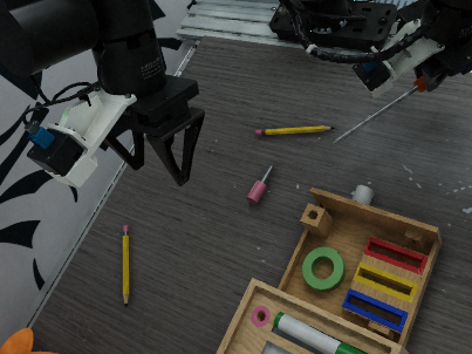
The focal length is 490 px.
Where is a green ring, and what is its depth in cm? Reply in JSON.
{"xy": [322, 253], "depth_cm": 58.2}
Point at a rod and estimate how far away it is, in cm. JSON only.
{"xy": [419, 81], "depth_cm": 60.9}
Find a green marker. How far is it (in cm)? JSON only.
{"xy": [335, 351], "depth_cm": 47.0}
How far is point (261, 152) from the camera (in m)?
0.717
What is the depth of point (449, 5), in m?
0.475
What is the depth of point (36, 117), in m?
0.714
